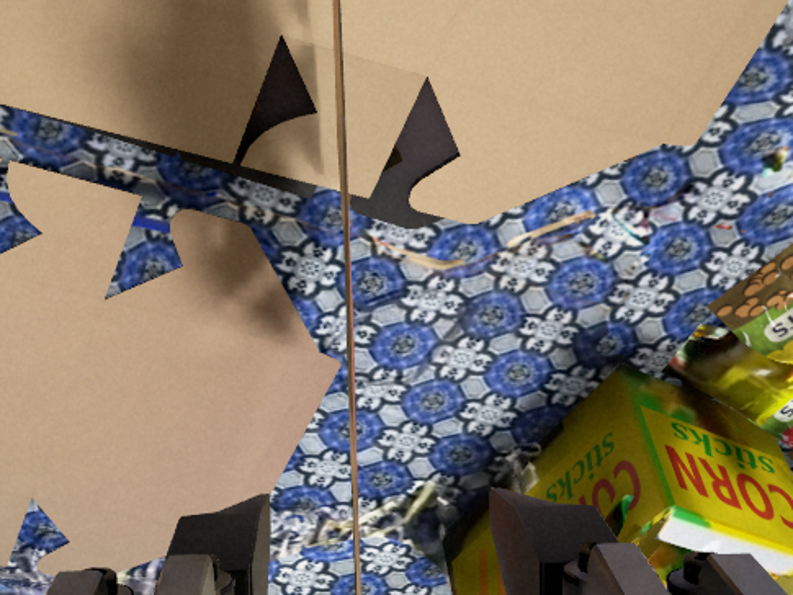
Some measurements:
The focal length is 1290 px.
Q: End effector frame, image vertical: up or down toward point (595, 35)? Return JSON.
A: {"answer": "up"}
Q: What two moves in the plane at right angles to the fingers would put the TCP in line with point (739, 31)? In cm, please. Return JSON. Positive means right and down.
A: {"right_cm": 18.1, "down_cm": -9.9}
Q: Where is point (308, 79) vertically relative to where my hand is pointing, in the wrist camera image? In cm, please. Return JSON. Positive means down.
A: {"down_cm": -7.8}
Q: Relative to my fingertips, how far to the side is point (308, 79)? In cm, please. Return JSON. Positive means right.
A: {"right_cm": -1.8}
